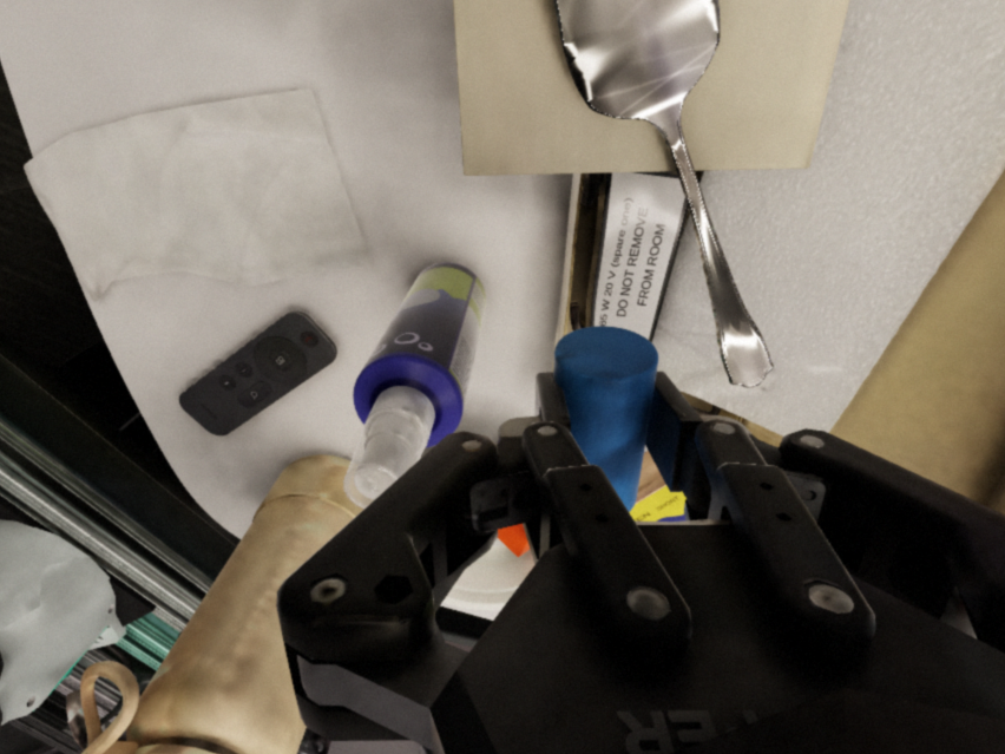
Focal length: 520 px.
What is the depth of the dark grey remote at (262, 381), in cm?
38.2
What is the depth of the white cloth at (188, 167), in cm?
31.4
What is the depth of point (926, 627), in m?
0.077
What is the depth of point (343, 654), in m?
0.077
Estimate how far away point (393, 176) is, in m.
0.323
